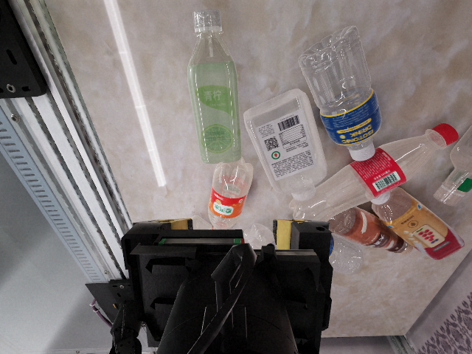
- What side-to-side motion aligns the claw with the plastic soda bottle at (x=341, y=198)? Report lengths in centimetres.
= right 16
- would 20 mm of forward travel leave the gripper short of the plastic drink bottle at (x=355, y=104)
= yes
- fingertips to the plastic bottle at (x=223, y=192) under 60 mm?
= no
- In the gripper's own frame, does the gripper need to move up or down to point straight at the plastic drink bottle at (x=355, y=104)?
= up
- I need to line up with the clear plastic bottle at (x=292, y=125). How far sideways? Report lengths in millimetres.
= right 72
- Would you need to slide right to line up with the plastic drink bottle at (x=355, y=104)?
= yes
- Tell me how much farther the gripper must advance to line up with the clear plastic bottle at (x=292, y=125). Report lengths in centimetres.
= 7
